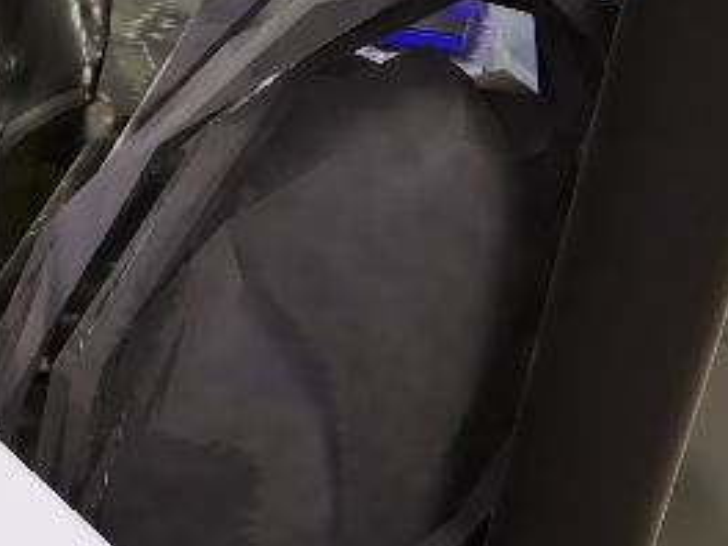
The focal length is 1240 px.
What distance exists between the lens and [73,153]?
1.619m

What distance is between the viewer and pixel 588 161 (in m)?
0.207

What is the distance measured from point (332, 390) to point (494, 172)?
0.165 feet

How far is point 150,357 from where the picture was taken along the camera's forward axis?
0.241 m

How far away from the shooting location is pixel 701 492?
4.628 feet

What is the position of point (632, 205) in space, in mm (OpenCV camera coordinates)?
(40, -11, 201)

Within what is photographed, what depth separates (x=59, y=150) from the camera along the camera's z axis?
5.279ft

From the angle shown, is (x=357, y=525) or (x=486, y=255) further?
(x=357, y=525)

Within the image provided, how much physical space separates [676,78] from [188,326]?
97 mm

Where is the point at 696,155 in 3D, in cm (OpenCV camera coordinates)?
(4.8, -1.8, 19.5)

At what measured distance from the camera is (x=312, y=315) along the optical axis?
231mm

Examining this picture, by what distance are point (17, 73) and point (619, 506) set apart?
110.6cm

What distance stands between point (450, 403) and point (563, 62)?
66 mm

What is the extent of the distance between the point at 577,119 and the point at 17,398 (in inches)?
4.39

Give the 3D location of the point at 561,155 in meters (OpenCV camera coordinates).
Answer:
(0.034, -0.021, 0.231)

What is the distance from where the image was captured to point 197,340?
0.234m

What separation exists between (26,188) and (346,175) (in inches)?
62.29

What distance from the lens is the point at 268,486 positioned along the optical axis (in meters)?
0.246

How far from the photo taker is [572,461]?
21.9 centimetres
